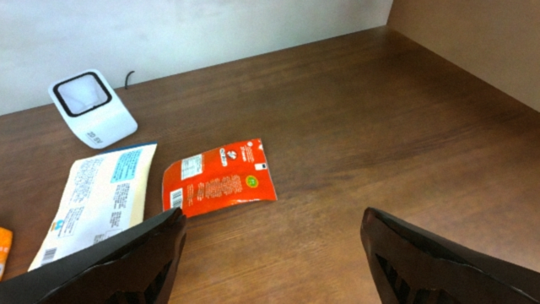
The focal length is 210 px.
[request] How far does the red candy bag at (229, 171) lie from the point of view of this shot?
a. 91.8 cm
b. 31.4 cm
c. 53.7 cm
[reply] b. 31.4 cm
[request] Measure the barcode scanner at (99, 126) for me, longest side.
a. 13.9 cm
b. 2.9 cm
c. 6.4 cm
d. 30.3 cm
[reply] a. 13.9 cm
